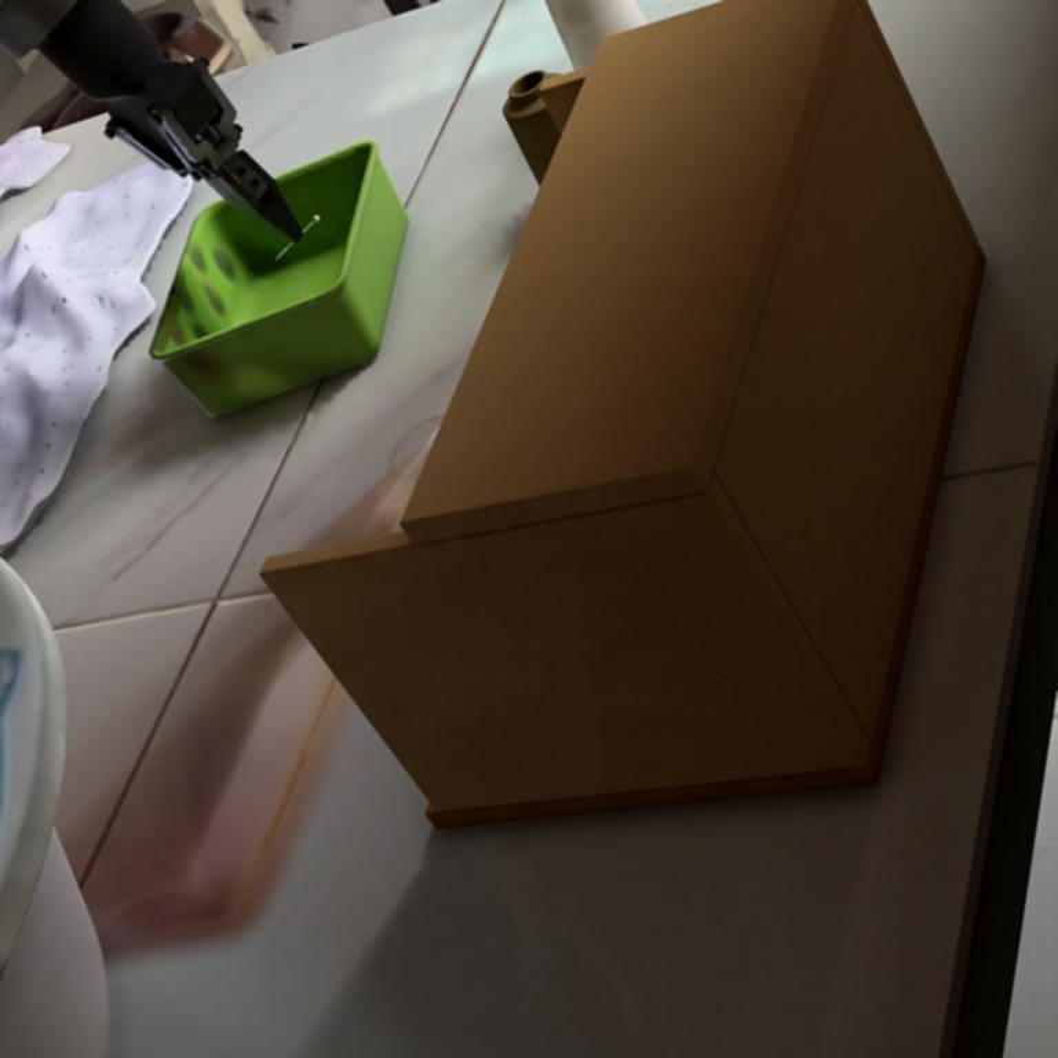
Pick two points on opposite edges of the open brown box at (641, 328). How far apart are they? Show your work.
Actual span ≈ 34.3 cm
Opposite edges: (540, 819), (708, 5)
Apparent span = √((708 - 540)² + (819 - 5)²) = 831 px
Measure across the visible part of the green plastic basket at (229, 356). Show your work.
Actual span ≈ 15.7 cm
Opposite edges: (151, 338), (406, 233)
Apparent span = √((406 - 151)² + (338 - 233)²) = 276 px
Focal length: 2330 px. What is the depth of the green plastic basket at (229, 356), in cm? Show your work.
Distance = focal length × actual span / apparent span = 2330 × 15.7 / 276 = 132.5 cm
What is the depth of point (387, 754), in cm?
99.4
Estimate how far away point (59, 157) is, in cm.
168.2
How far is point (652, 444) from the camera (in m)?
0.77
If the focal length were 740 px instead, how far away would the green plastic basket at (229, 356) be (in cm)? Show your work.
Distance = focal length × actual span / apparent span = 740 × 15.7 / 276 = 42.1 cm
